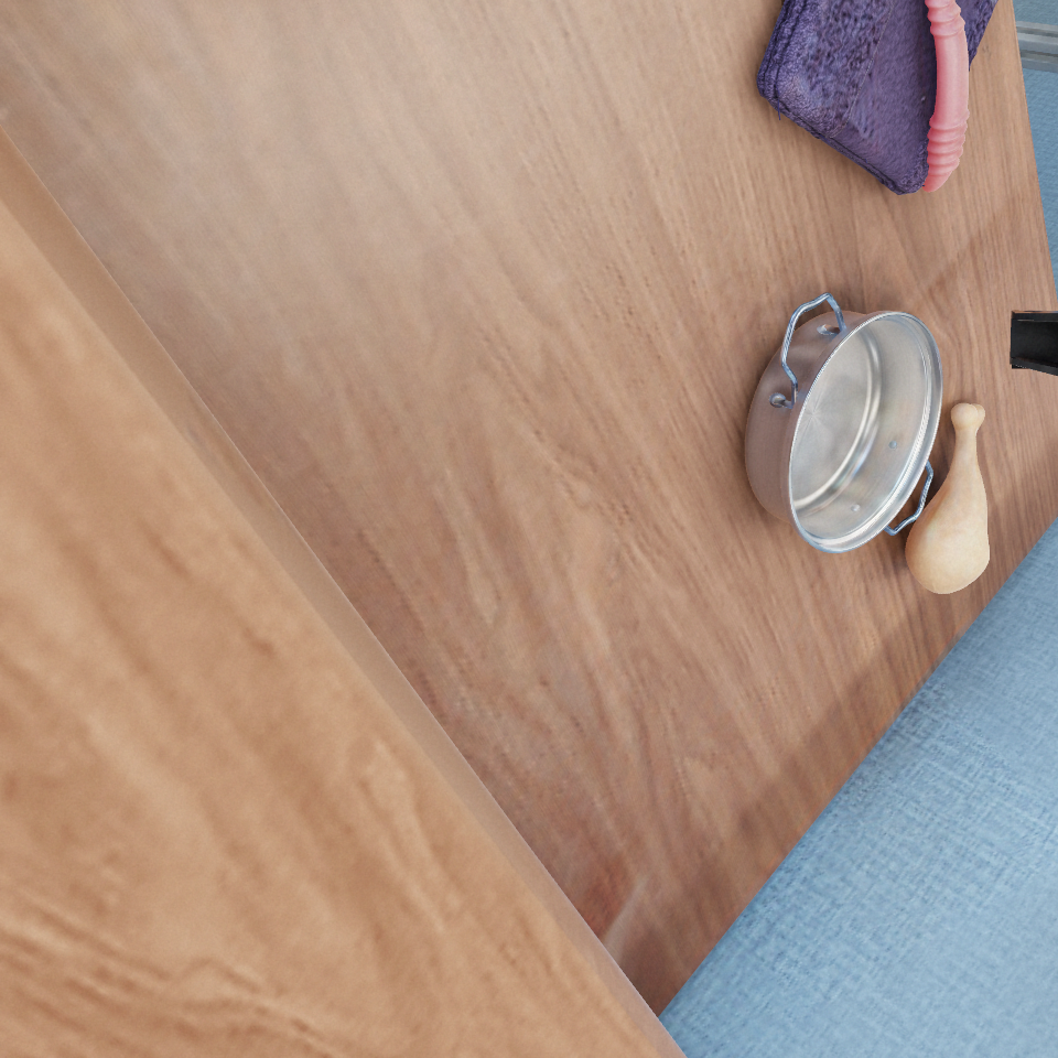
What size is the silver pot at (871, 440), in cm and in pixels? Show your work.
Real span ≈ 9.5 cm
Edge pixels: (814, 547), (874, 312)
Span in pixels = √((874 - 814)² + (547 - 312)²) = 243 px
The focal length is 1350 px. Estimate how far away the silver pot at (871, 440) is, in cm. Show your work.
Depth = focal length × real span / span in pixels = 1350 × 9.5 / 243 = 52.8 cm
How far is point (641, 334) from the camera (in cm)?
46.2
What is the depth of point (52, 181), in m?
0.305
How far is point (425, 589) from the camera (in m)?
0.428
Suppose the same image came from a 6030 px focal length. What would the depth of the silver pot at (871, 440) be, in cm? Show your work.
Depth = focal length × real span / span in pixels = 6030 × 9.5 / 243 = 235.7 cm
